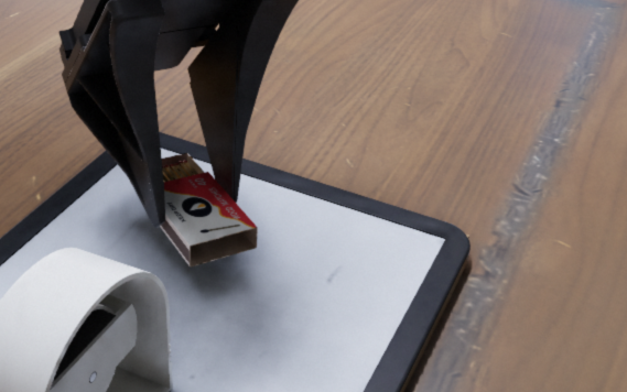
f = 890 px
Prompt: Which object lies further away from the lens, the spot at pixel (15, 343) or the spot at pixel (403, 352)?
Response: the spot at pixel (403, 352)

Prompt: Is the spot at pixel (620, 8) less than 10 inches out from the lens?
Response: nope

Prompt: Which object, the spot at pixel (425, 246) or the spot at pixel (396, 96), has more distance to the camera?
Response: the spot at pixel (396, 96)

Prompt: Is the spot at pixel (338, 87) less than 12 inches away from where the picture was taken?
Response: nope

Prompt: Guess how far the spot at pixel (534, 389) is from the lens.
Response: about 16.0 inches

